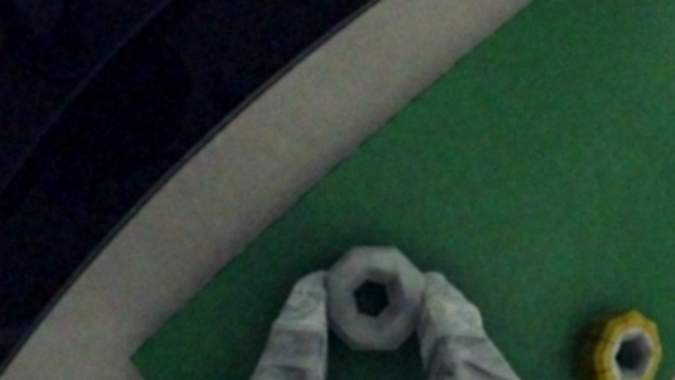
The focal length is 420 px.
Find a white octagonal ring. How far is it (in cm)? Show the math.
Position in the image: (372, 332)
Opposite edges: (373, 246), (373, 349)
Size in the image = 349 - 246 = 103 px
Actual size ≈ 2.8 cm
Depth = focal length * actual size / size in the image = 420 * 2.8 / 103 = 11.4 cm
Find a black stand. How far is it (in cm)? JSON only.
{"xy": [38, 18], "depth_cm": 13.3}
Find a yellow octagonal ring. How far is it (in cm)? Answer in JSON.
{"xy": [636, 357], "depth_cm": 11.4}
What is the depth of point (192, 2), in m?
0.15
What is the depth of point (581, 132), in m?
0.14
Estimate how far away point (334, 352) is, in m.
0.12
